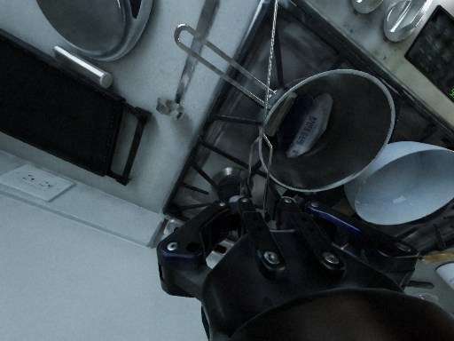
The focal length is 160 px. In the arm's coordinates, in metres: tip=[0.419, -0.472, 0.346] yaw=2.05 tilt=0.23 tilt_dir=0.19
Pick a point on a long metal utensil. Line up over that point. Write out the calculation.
Long metal utensil: pixel (176, 114)
Where the gripper would land: (245, 123)
Error right in the picture ≈ -0.140 m
Error up in the picture ≈ 0.031 m
Picture right, in the arm's axes = (cos(yaw), sin(yaw)) = (cos(2.05), sin(2.05)) = (-0.461, 0.887)
Picture up, in the arm's axes = (-sin(yaw), cos(yaw)) = (-0.887, -0.461)
Move = error right * picture right + error up * picture up = -0.140 * (-0.461, 0.887) + 0.031 * (-0.887, -0.461) = (0.037, -0.138) m
New position = tip + move = (0.419, -0.472) + (0.037, -0.138) = (0.456, -0.610) m
Distance to move = sqrt(0.037^2 + (-0.138)^2) = 0.143 m
Lined up already (within 0.02 m)? 0.143 >= 0.02, so no
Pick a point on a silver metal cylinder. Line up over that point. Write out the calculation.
Silver metal cylinder: pixel (89, 72)
Where the gripper would land: (245, 123)
Error right in the picture ≈ -0.305 m
Error up in the picture ≈ 0.096 m
Picture right, in the arm's axes = (cos(yaw), sin(yaw)) = (cos(2.05), sin(2.05)) = (-0.461, 0.887)
Picture up, in the arm's axes = (-sin(yaw), cos(yaw)) = (-0.887, -0.461)
Move = error right * picture right + error up * picture up = -0.305 * (-0.461, 0.887) + 0.096 * (-0.887, -0.461) = (0.055, -0.315) m
New position = tip + move = (0.419, -0.472) + (0.055, -0.315) = (0.474, -0.787) m
Distance to move = sqrt(0.055^2 + (-0.315)^2) = 0.320 m
Lined up already (within 0.02 m)? 0.320 >= 0.02, so no
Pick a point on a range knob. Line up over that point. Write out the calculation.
Range knob: pixel (408, 13)
Where the gripper would land: (245, 123)
Error right in the picture ≈ 0.219 m
Error up in the picture ≈ 0.187 m
Picture right, in the arm's axes = (cos(yaw), sin(yaw)) = (cos(2.05), sin(2.05)) = (-0.461, 0.887)
Picture up, in the arm's axes = (-sin(yaw), cos(yaw)) = (-0.887, -0.461)
Move = error right * picture right + error up * picture up = 0.219 * (-0.461, 0.887) + 0.187 * (-0.887, -0.461) = (-0.267, 0.108) m
New position = tip + move = (0.419, -0.472) + (-0.267, 0.108) = (0.152, -0.364) m
Distance to move = sqrt((-0.267)^2 + 0.108^2) = 0.288 m
Lined up already (within 0.02 m)? 0.288 >= 0.02, so no
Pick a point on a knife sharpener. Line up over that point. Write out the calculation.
Knife sharpener: pixel (304, 130)
Where the gripper would land: (245, 123)
Error right in the picture ≈ 0.103 m
Error up in the picture ≈ 0.018 m (measured parallel to the ground, though from here the point appears below the landing spot)
Picture right, in the arm's axes = (cos(yaw), sin(yaw)) = (cos(2.05), sin(2.05)) = (-0.461, 0.887)
Picture up, in the arm's axes = (-sin(yaw), cos(yaw)) = (-0.887, -0.461)
Move = error right * picture right + error up * picture up = 0.103 * (-0.461, 0.887) + 0.018 * (-0.887, -0.461) = (-0.063, 0.083) m
New position = tip + move = (0.419, -0.472) + (-0.063, 0.083) = (0.356, -0.389) m
Distance to move = sqrt((-0.063)^2 + 0.083^2) = 0.104 m
Lined up already (within 0.02 m)? 0.104 >= 0.02, so no
